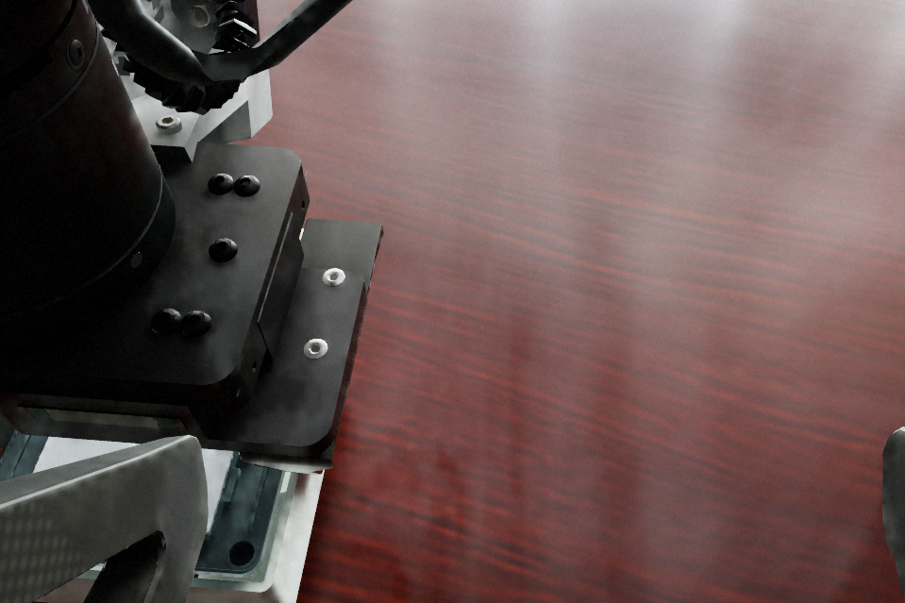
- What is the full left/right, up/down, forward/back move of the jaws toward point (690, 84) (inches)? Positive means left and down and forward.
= [-3.5, -0.7, 12.5]
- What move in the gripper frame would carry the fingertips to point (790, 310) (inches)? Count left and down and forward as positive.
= [-4.3, 2.3, 8.0]
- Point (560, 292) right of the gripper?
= yes
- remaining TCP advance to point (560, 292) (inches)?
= 8.3
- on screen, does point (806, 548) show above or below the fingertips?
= below
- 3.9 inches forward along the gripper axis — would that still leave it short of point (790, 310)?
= yes
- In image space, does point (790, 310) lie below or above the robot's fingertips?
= above
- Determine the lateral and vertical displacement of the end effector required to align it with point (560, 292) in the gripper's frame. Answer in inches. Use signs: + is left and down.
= [-0.7, 2.1]
